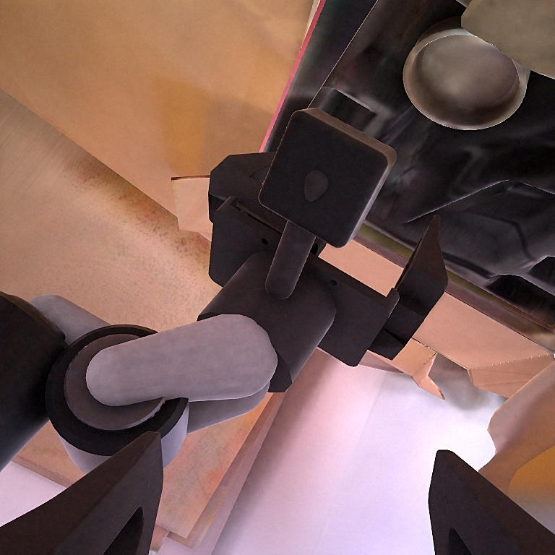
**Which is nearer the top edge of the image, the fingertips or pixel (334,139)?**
Pixel (334,139) is nearer the top of the image than the fingertips.

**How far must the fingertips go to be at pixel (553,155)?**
That's about 37cm.

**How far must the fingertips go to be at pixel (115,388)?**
That's about 11cm.

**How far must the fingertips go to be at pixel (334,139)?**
That's about 13cm.

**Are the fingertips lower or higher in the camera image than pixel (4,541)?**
In the camera image, the fingertips appear higher than pixel (4,541).

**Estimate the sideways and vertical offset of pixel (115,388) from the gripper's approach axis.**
Go 7cm left and 4cm down.

